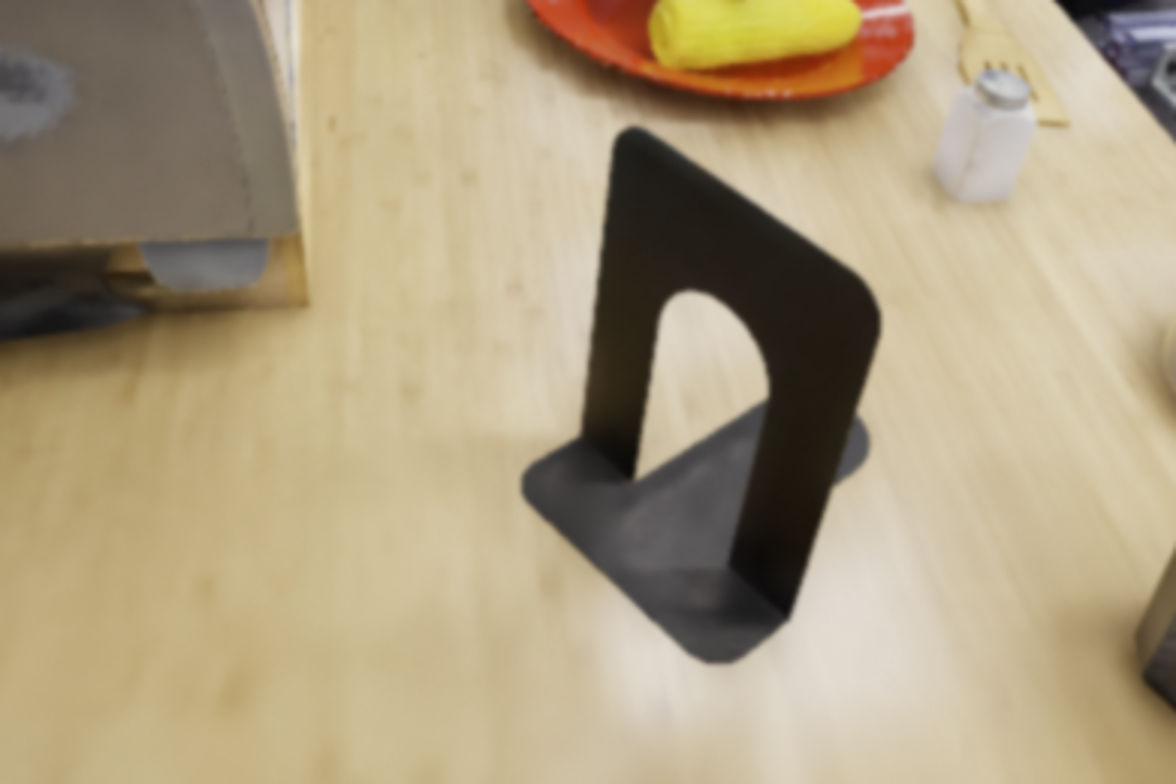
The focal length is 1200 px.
Prompt: Determine whether the small white bottle at (999,110) is narrower than 10 cm.
A) No
B) Yes
Response: B

Prompt: What's the biggest dimension of the small white bottle at (999,110)?
A) 7.4 cm
B) 5.2 cm
Response: A

Prompt: Taking depth into account, what's the distance between the yellow toy corn cob at (689,16) and the black bookend at (689,541)?
A) 241.9 cm
B) 35.4 cm
C) 127.4 cm
D) 67.1 cm
Response: B

